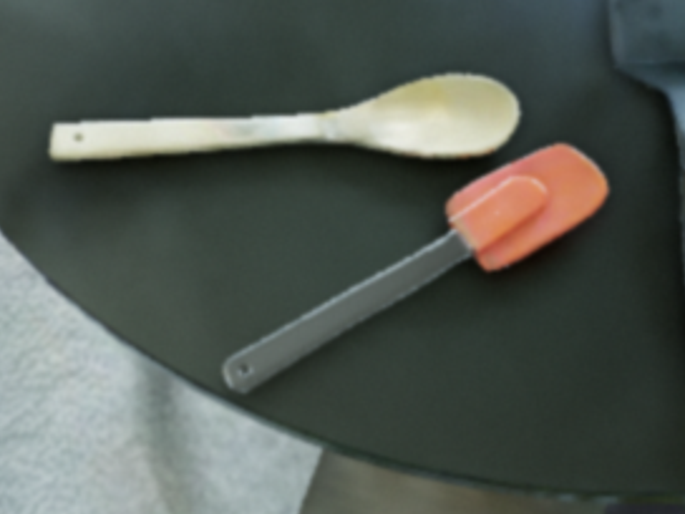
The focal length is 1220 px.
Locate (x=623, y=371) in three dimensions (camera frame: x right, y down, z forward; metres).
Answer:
(0.159, 0.064, 0.709)

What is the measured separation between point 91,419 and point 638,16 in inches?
37.40

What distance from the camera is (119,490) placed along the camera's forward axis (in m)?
1.48

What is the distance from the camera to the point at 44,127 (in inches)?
31.67

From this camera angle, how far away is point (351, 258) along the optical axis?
750mm

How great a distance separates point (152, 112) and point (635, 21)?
0.32m

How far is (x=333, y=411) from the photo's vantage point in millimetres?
711

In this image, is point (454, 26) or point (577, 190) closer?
point (577, 190)

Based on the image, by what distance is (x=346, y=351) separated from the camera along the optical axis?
0.72 m

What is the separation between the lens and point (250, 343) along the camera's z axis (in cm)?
73.1

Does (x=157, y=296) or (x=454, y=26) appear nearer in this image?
(x=157, y=296)

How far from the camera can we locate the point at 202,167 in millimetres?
783

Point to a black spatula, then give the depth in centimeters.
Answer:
(683, 49), 78.6 centimeters

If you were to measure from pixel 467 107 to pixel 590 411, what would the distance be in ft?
0.68

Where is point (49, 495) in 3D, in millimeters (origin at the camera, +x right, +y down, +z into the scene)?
(-351, 282, 1479)

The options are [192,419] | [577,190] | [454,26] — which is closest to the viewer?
[577,190]

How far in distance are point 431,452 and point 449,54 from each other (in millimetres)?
267

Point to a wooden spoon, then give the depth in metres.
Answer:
(436, 109), 0.783 metres

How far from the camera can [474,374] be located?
0.71 m

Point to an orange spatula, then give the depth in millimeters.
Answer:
(494, 202), 745 millimeters
